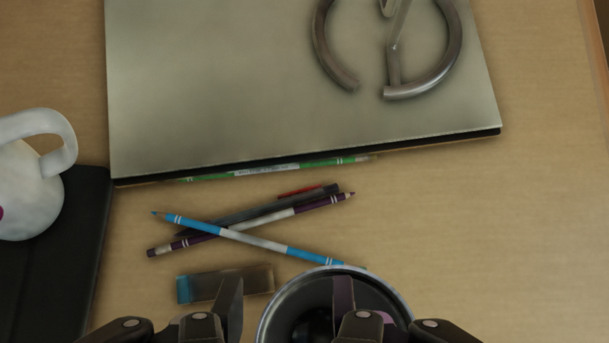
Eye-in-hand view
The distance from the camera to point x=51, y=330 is 41.1 centimeters.
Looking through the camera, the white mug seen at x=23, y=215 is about 38.2 centimeters away.
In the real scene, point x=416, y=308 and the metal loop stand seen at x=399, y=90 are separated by 18.8 centimeters, point to point.
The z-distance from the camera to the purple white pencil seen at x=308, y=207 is 44.8 centimeters.
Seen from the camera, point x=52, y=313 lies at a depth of 41.5 centimeters.
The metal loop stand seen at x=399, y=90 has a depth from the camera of 45.4 centimeters.
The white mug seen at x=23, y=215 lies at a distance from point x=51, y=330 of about 9.9 centimeters.
